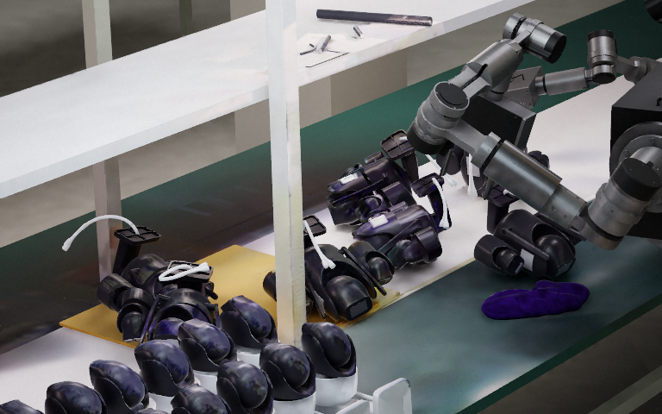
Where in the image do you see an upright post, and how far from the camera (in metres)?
(287,160), 3.601 metres

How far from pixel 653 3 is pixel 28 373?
48.88 inches

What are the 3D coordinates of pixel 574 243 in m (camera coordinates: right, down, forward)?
(0.468, 0.070, 4.078)

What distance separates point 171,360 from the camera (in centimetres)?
335.9

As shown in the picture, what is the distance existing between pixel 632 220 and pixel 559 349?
41.5cm

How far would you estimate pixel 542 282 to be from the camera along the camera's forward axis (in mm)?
3932

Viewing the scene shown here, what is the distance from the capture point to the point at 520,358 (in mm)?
3665

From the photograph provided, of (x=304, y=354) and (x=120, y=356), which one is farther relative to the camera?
(x=120, y=356)

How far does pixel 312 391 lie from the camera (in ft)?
10.952

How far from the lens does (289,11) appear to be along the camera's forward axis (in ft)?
11.588

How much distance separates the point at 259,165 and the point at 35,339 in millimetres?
1040

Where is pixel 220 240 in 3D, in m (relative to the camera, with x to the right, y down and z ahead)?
(-0.223, 0.067, 4.266)

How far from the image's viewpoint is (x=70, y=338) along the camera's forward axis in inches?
149.63

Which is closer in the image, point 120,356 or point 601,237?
point 601,237

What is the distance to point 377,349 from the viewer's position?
3715 millimetres

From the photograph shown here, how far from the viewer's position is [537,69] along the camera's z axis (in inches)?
168.68

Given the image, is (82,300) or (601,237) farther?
(82,300)

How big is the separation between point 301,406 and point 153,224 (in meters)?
1.103
